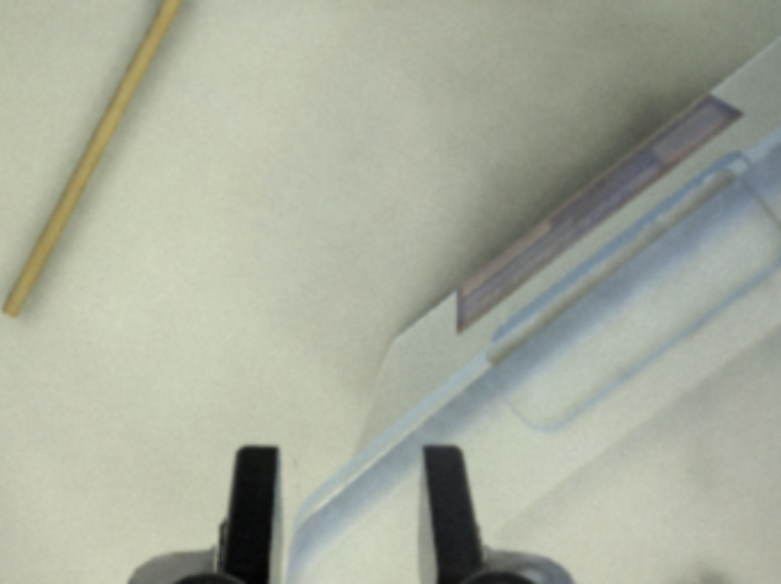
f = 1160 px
The in-plane displacement between the gripper axis and the point at (211, 165) amounts to 4 cm left and 1 cm up.
In the pointing direction, the distance still to close between the jaws and the wooden chopstick seen at (23, 293) is 17 cm.
The along-axis distance from the fingertips to the point at (211, 165) works out to 17 cm.
